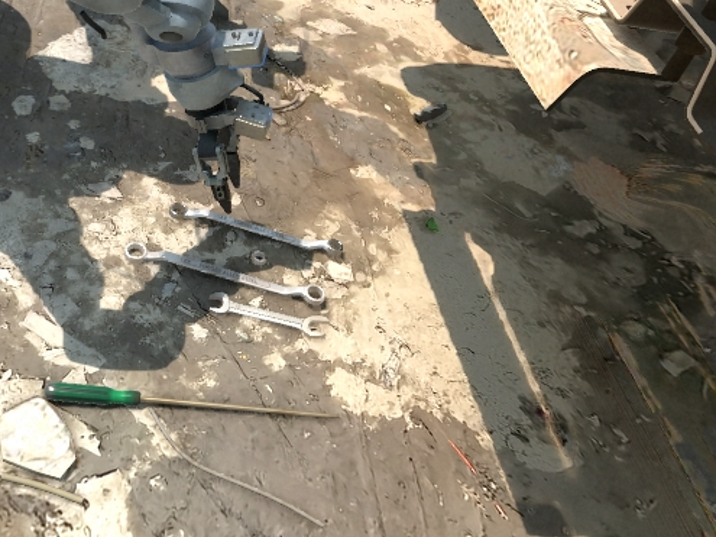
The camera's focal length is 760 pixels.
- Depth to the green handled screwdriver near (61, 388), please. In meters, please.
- 0.86 m
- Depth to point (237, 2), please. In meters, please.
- 1.58 m
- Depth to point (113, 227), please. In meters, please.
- 1.08 m
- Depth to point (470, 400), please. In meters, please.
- 1.04 m
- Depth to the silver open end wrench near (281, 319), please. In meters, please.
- 1.04 m
